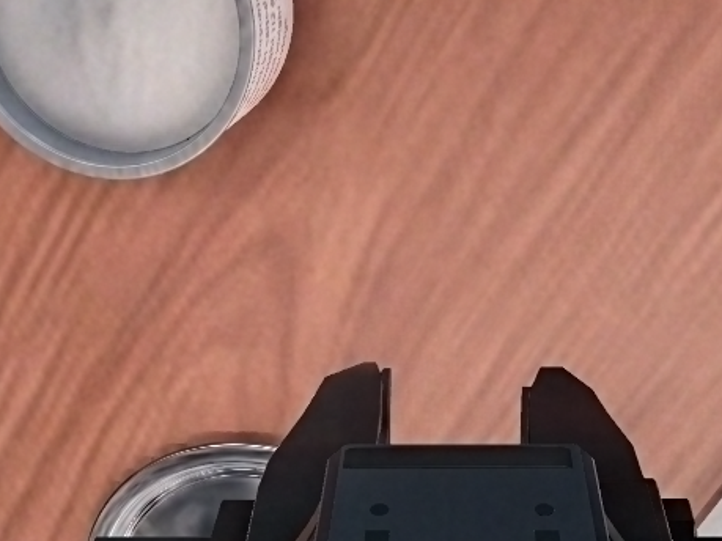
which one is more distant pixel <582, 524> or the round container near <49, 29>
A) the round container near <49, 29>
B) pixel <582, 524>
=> A)
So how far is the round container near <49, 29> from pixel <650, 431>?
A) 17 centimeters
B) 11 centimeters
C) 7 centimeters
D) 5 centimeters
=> A)
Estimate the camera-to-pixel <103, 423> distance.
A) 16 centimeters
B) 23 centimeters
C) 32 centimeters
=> C)
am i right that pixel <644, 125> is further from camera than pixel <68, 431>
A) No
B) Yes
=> A)
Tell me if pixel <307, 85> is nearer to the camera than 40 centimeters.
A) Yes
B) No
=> A)
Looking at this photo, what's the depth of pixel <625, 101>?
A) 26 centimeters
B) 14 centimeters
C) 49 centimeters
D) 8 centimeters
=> A)
